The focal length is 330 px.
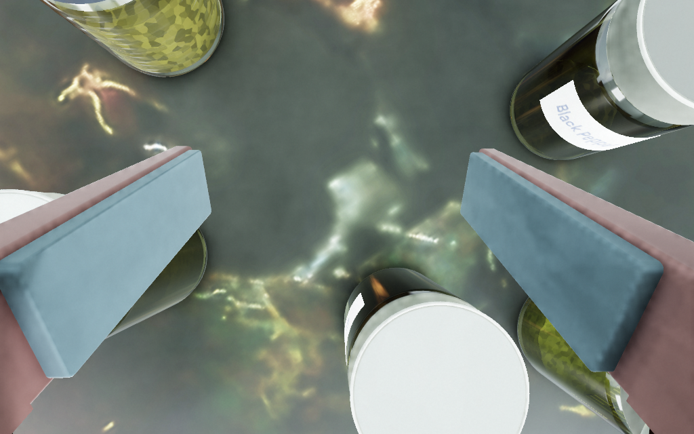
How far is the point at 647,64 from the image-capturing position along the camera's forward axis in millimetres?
144

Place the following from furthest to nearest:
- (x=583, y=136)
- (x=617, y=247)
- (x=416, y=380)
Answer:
(x=583, y=136), (x=416, y=380), (x=617, y=247)

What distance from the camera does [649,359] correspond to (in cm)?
4.4

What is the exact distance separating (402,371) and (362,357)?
0.058 feet

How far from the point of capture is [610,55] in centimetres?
15.9

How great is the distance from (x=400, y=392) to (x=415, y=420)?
0.043 feet

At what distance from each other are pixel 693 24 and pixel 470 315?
0.161m

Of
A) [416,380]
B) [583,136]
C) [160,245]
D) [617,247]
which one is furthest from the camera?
[583,136]

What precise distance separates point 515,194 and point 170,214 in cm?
7.7

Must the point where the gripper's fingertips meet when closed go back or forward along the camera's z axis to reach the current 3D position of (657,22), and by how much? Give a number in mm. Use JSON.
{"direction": "forward", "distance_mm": 34}

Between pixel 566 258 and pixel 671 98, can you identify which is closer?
pixel 566 258

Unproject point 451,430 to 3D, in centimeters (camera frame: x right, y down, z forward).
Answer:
(4.4, 8.9, 13.8)

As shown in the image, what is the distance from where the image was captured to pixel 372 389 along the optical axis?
0.137m

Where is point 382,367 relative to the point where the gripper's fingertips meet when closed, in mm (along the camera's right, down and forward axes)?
(18, 78, 28)

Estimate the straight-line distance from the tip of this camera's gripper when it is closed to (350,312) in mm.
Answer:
121

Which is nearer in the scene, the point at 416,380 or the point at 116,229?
the point at 116,229

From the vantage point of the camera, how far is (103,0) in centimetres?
16.5

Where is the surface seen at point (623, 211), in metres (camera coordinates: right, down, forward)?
(0.046, -0.001, 0.055)

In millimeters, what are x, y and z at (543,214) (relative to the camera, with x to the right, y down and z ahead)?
(37, 0, 61)

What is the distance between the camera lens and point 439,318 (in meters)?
0.139

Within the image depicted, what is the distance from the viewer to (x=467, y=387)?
138 mm

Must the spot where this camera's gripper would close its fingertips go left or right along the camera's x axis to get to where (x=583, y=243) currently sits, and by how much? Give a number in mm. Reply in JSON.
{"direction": "right", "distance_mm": 40}

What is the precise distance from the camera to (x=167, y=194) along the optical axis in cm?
7.4

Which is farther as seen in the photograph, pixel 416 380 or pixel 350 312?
pixel 350 312

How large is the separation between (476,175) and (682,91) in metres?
0.130

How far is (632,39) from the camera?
0.147 meters

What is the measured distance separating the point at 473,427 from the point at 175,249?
137 millimetres
